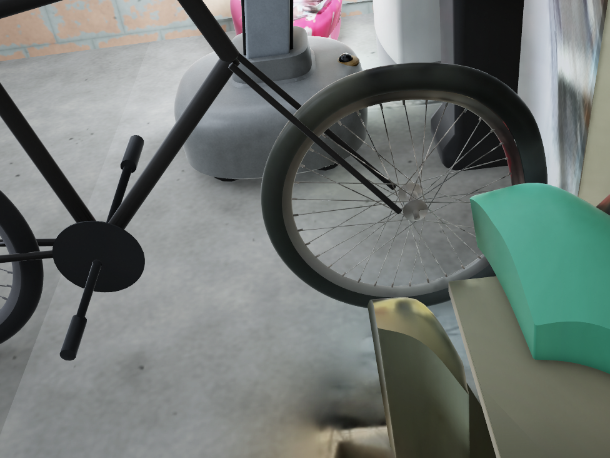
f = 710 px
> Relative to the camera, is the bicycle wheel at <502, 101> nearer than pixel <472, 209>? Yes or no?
no
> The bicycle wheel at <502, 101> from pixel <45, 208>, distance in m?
1.41 m
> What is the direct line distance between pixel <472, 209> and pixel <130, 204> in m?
0.66 m
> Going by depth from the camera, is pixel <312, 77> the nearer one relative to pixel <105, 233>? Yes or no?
no
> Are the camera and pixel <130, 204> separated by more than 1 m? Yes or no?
yes
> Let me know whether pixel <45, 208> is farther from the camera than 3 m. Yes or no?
no
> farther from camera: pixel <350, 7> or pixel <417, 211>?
pixel <350, 7>
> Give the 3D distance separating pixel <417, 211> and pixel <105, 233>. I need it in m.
0.60 m
